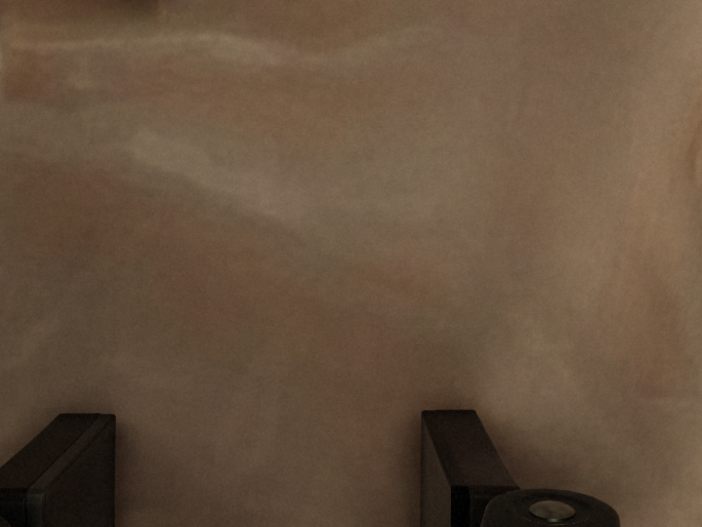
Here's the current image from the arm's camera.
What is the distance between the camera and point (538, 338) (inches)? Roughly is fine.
Somewhere near 5in.
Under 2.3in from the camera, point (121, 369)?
No.
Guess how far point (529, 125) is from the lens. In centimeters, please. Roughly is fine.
About 14cm.
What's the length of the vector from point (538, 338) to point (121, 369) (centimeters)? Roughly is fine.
I get 5cm.
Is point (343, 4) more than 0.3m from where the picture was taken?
No.
